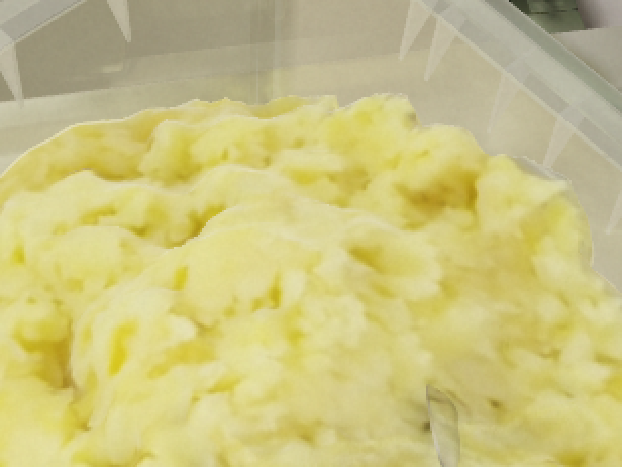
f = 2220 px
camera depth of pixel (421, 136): 82 cm
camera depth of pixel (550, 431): 80 cm
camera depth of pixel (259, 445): 72 cm
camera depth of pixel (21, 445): 75 cm
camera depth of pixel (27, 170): 84 cm
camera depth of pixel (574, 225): 82 cm
